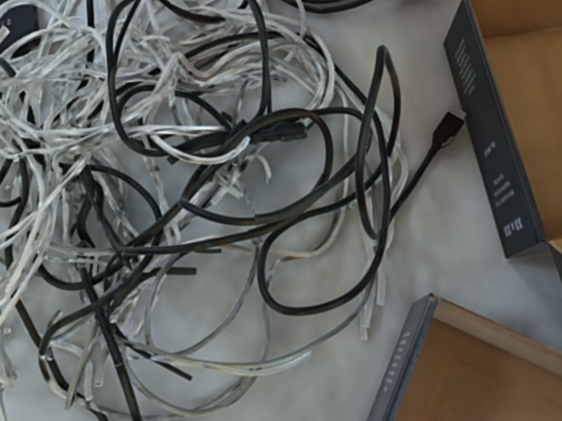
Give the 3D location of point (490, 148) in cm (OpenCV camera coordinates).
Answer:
(19.2, -5.7, 47.0)

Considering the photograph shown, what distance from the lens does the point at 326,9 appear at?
553 millimetres

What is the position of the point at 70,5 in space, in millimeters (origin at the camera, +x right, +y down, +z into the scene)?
(-234, -231, 576)

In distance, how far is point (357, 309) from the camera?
0.428 metres

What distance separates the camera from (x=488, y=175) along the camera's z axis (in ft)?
1.595

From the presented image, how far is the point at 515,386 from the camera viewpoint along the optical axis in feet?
1.492

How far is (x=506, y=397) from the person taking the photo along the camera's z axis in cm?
45.3

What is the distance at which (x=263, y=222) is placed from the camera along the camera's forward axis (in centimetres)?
35.3

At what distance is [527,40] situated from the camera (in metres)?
0.537

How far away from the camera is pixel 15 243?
49.2 cm

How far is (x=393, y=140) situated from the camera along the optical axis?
1.603ft

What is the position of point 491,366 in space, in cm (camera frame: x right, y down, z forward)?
(18.3, 13.4, 46.0)
